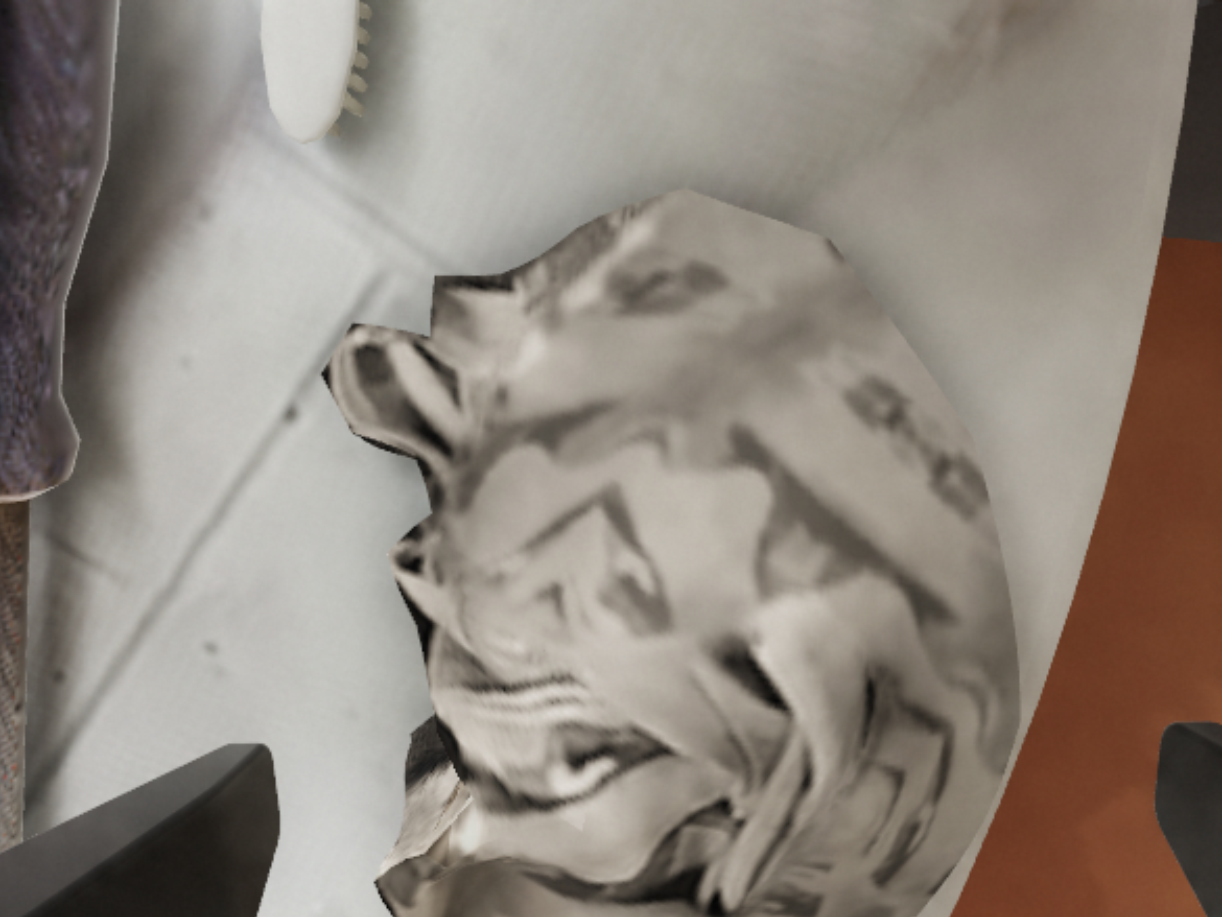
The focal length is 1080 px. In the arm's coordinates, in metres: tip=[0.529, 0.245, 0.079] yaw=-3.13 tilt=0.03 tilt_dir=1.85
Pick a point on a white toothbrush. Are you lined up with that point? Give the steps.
White toothbrush: pixel (297, 84)
Spot straight below the gripper: (693, 712)
Offset right in the image: about -0.045 m
Offset up in the image: about 0.072 m
Image right, in the arm's axes = (cos(yaw), sin(yaw)) = (cos(-3.13), sin(-3.13)) = (-1.000, -0.012)
Image up, in the arm's axes = (-sin(yaw), cos(yaw)) = (0.012, -1.000)
Move = offset right * image right + offset up * image up = -0.045 * (-1.000, -0.012) + 0.072 * (0.012, -1.000) = (0.046, -0.071) m
Goal = tip + move = (0.529, 0.245) + (0.046, -0.071) = (0.575, 0.174) m
Length of the move = sqrt(0.046^2 + (-0.071)^2) = 0.085 m
Lined up (within 0.02 m)? 0.085 >= 0.02, so no
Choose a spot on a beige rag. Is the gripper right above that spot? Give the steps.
Beige rag: pixel (711, 448)
Spot straight below the gripper: (693, 712)
Offset right in the image: about 0.003 m
Offset up in the image: about 0.027 m
Image right, in the arm's axes = (cos(yaw), sin(yaw)) = (cos(-3.13), sin(-3.13)) = (-1.000, -0.012)
Image up, in the arm's axes = (-sin(yaw), cos(yaw)) = (0.012, -1.000)
Move = offset right * image right + offset up * image up = 0.003 * (-1.000, -0.012) + 0.027 * (0.012, -1.000) = (-0.003, -0.027) m
Goal = tip + move = (0.529, 0.245) + (-0.003, -0.027) = (0.526, 0.218) m
Length of the move = sqrt((-0.003)^2 + (-0.027)^2) = 0.027 m
Lined up (within 0.02 m)? 0.027 >= 0.02, so no
